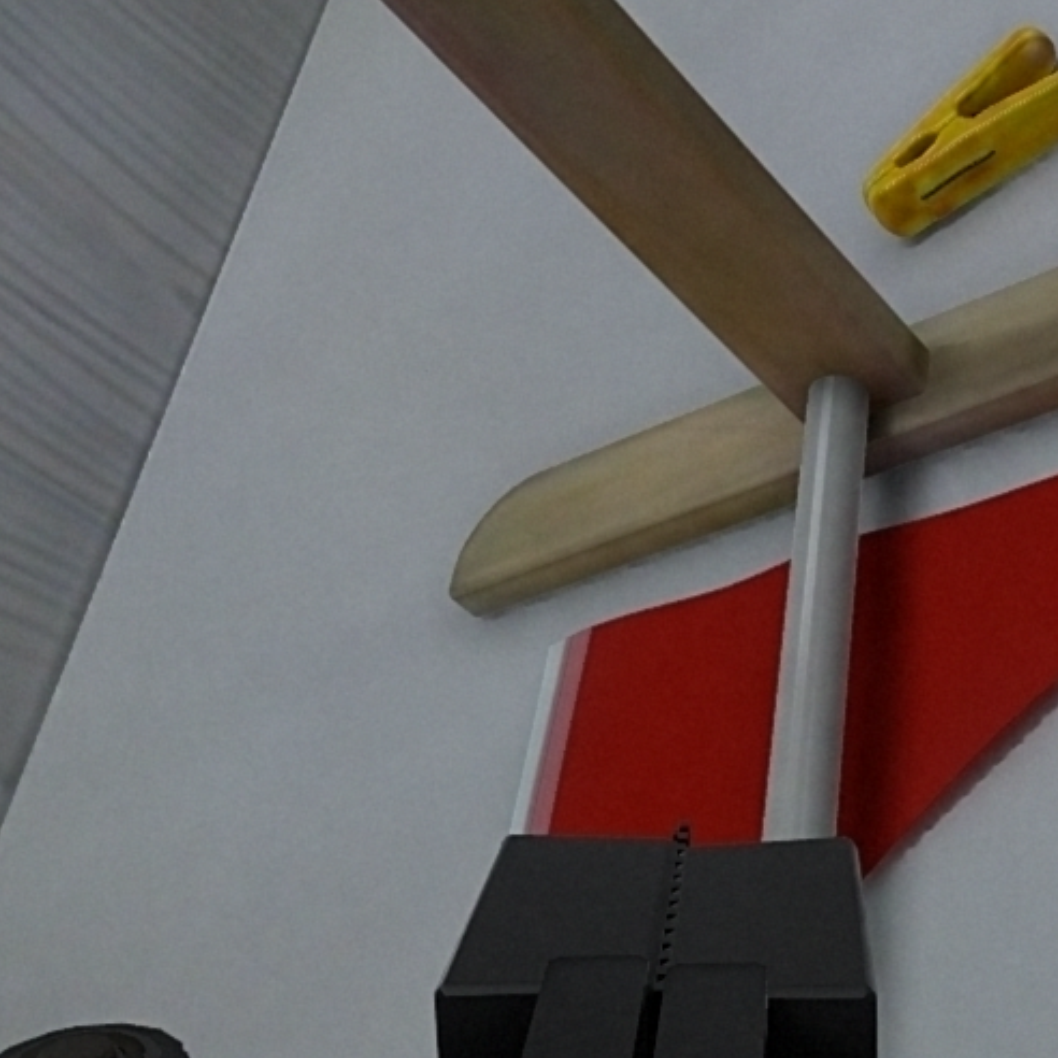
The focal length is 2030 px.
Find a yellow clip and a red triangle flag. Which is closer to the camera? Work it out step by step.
Yellow clip: pixel (910, 183), depth ~ 43.8 cm
Red triangle flag: pixel (927, 682), depth ~ 36.5 cm
Comparison: 36.5 < 43.8
Closer: red triangle flag
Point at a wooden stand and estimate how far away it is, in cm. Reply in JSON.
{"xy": [616, 149], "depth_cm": 35.5}
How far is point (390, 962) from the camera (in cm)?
41.1
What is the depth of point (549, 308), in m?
0.53
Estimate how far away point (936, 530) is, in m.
0.39
